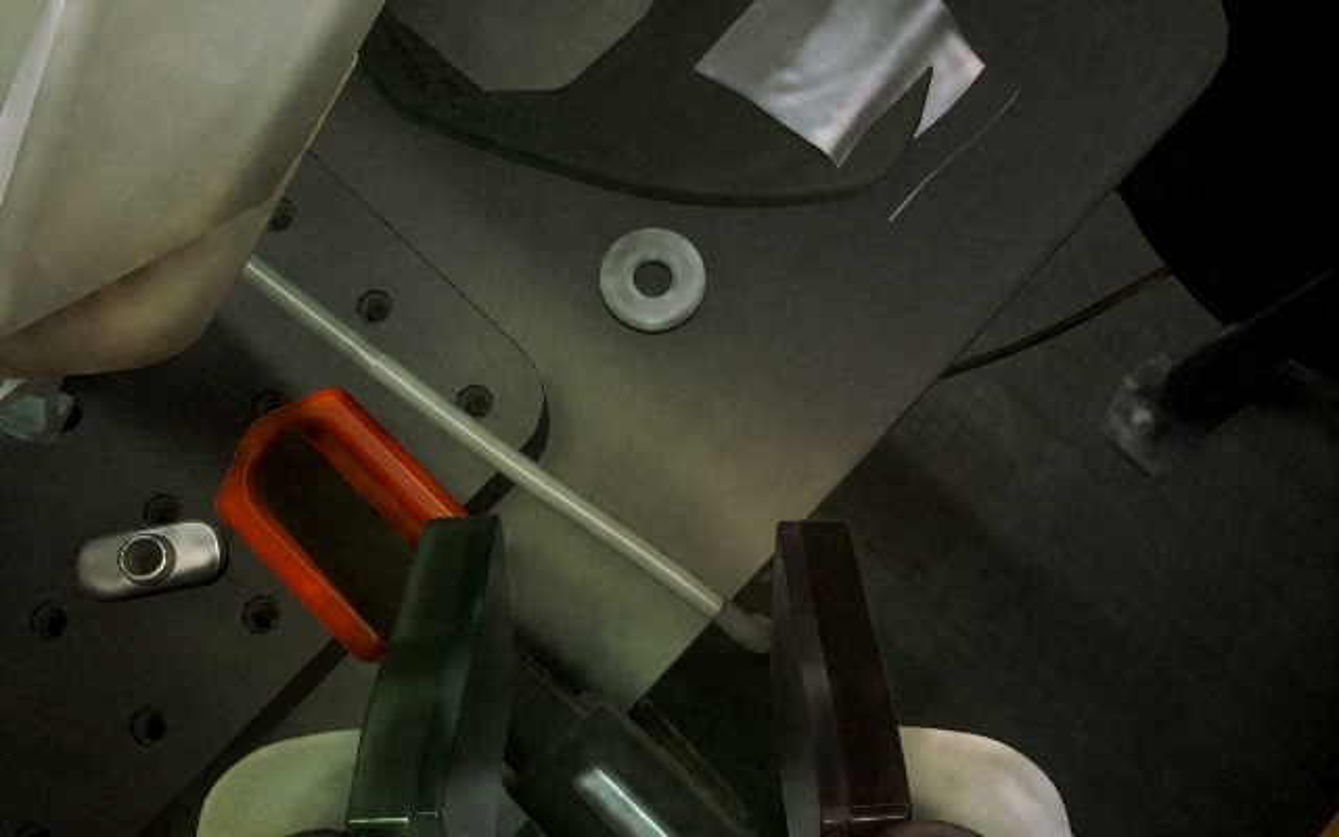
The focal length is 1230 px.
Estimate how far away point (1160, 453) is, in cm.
105.3
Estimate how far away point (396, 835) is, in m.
0.089
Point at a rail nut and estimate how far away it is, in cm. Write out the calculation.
Pixel: (183, 555)
Edge pixels: (77, 575), (227, 547)
Size in pixels = √((227 − 77)² + (575 − 547)²) = 153 px
True size ≈ 2.5 cm
Depth = focal length × true size ÷ size in pixels = 1230 × 2.5 ÷ 153 = 20.1 cm
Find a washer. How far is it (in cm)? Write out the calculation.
Pixel: (678, 296)
Edge pixels: (652, 225), (652, 334)
Size in pixels = 334 − 225 = 109 px
True size ≈ 2.1 cm
Depth = focal length × true size ÷ size in pixels = 1230 × 2.1 ÷ 109 = 23.7 cm
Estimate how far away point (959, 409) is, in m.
1.092
